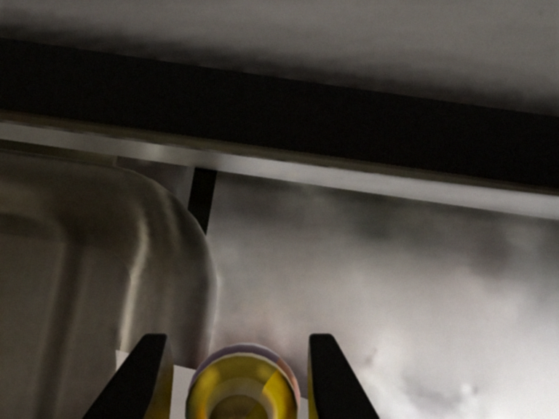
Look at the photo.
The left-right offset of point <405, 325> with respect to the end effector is 4.2 cm to the right.
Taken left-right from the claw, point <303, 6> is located 1.0 cm to the right.
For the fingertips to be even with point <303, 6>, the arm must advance 1.8 cm.
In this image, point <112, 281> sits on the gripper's left.
